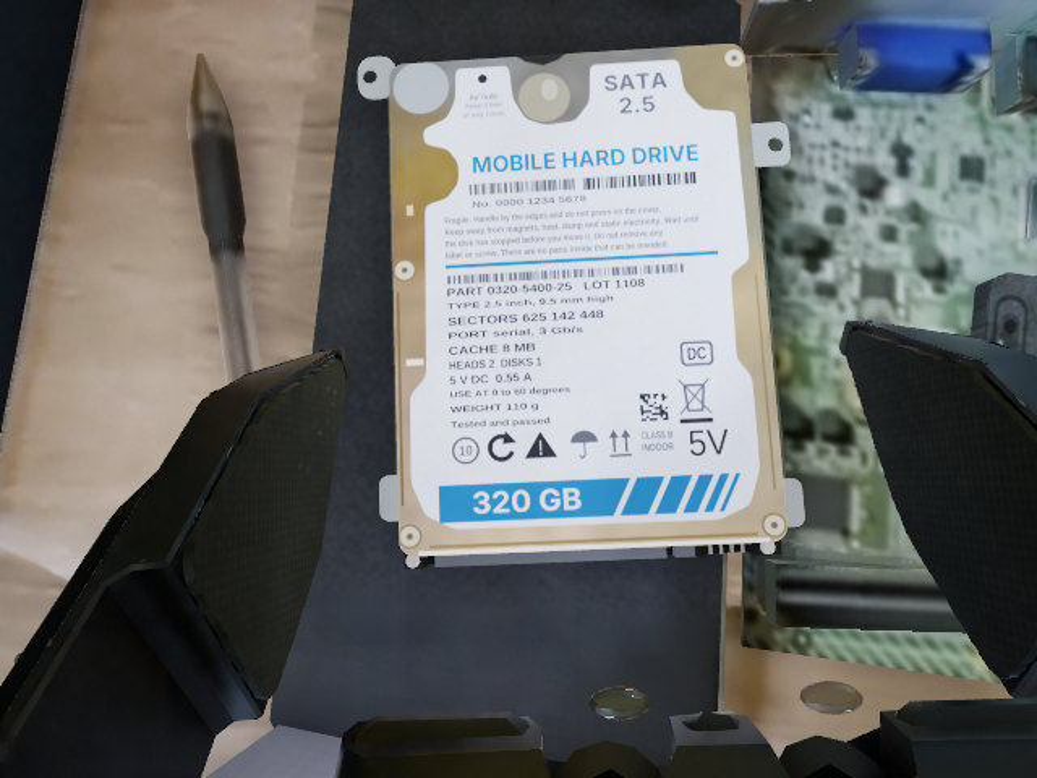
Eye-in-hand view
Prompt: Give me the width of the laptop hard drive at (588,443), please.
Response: about 7.1 cm

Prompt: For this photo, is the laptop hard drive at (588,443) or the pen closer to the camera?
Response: the laptop hard drive

